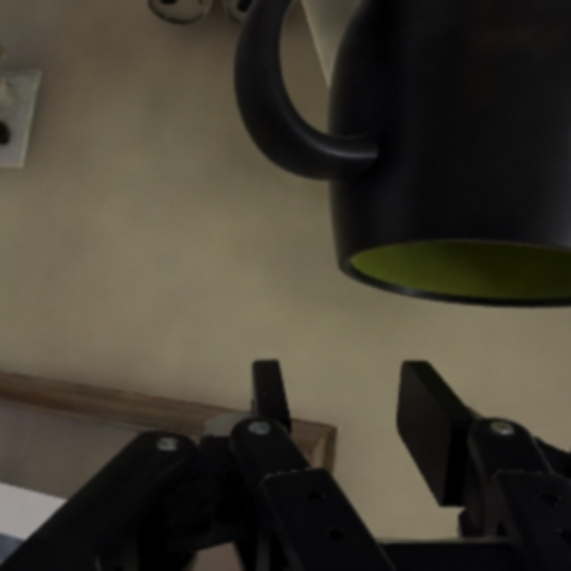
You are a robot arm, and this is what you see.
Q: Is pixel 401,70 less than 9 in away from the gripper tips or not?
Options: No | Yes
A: Yes
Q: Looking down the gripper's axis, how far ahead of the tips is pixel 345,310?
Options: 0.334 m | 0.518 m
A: 0.334 m
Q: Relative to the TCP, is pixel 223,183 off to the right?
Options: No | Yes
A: No
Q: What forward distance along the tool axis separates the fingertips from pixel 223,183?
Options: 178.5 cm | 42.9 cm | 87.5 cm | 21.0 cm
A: 42.9 cm
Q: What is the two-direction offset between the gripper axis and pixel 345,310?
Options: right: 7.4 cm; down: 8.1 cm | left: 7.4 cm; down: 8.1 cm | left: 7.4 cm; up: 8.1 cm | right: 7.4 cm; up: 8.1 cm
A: right: 7.4 cm; down: 8.1 cm
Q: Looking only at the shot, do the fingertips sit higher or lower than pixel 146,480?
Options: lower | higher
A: higher
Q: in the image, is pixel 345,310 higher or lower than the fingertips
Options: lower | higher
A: higher
